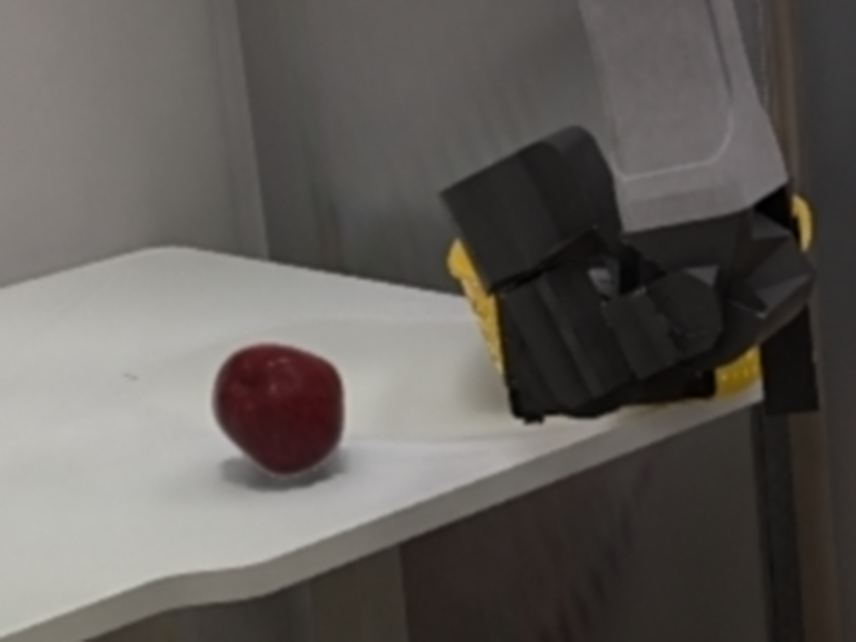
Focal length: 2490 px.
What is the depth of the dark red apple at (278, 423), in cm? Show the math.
Actual size ≈ 7.0 cm
Edge pixels: (278, 342), (278, 476)
Size in pixels = 476 − 342 = 134 px
Distance from the camera = focal length × actual size / size in pixels = 2490 × 7.0 / 134 = 130.1 cm
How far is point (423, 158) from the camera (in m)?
1.752
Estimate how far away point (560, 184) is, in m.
1.071
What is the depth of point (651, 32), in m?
1.025
